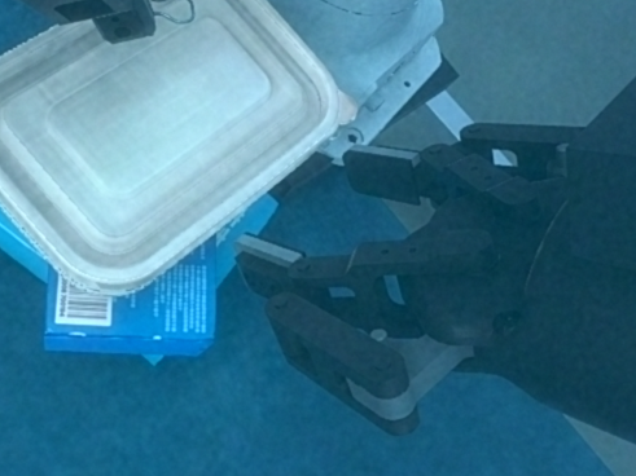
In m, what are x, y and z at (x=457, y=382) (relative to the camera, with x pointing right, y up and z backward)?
(0.107, -0.114, -0.518)

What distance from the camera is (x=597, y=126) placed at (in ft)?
0.416

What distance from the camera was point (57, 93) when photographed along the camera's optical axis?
0.292m

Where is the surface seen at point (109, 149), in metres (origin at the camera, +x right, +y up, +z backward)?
(-0.095, 0.040, -0.289)

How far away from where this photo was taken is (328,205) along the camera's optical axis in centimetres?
52.9

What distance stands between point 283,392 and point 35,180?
24.8cm

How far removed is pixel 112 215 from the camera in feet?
0.924

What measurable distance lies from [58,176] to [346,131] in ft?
0.951

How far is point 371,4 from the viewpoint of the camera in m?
0.387

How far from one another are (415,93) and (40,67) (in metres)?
0.345

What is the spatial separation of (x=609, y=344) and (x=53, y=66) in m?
0.263

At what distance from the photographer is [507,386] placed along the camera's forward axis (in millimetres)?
534

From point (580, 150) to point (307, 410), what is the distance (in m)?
0.373

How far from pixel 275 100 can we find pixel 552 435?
1.207ft

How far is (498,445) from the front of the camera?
51.3 cm

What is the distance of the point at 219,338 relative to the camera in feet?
1.499

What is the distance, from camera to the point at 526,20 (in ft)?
5.918

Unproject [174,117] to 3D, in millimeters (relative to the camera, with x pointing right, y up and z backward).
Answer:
(-69, 57, -307)
